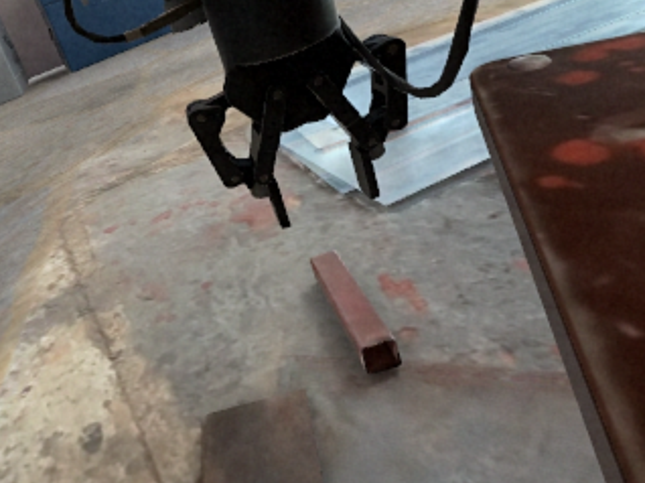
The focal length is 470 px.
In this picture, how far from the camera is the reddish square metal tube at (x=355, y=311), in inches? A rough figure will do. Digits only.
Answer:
15
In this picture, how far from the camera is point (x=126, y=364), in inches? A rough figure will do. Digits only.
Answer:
16
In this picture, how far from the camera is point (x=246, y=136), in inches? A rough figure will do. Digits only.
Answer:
31
